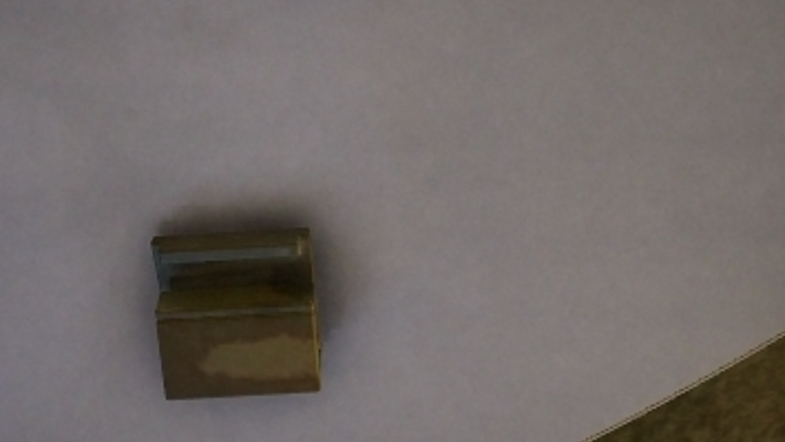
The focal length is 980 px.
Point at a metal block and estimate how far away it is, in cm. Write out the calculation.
Location: (270, 345)
Opposite edges: (232, 232), (242, 395)
Span in pixels = √((242 - 232)² + (395 - 232)²) = 163 px
True span ≈ 4.5 cm
Depth = focal length · true span / span in pixels = 980 · 4.5 / 163 = 27.1 cm
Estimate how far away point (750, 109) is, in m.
0.252
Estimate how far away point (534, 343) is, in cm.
28.8
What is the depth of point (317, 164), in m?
0.257
